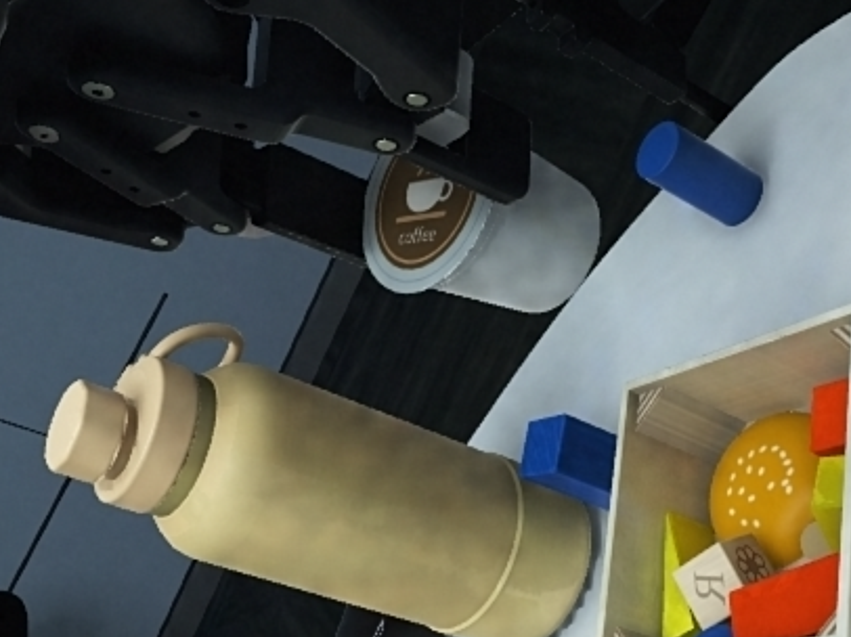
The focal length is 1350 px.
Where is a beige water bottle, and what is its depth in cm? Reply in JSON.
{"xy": [451, 550], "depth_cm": 63.1}
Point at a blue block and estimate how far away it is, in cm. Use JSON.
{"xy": [579, 459], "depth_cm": 63.3}
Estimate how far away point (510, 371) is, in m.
2.193
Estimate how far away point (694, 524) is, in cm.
60.4
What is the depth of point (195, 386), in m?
0.580
